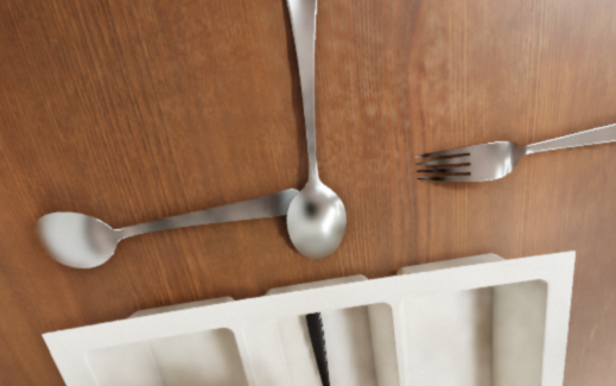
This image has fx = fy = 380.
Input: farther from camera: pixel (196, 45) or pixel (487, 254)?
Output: pixel (487, 254)
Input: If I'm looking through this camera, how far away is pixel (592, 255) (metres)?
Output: approximately 0.292 meters
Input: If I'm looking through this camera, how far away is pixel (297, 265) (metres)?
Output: approximately 0.287 meters
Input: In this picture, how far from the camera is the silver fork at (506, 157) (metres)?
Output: approximately 0.246 meters
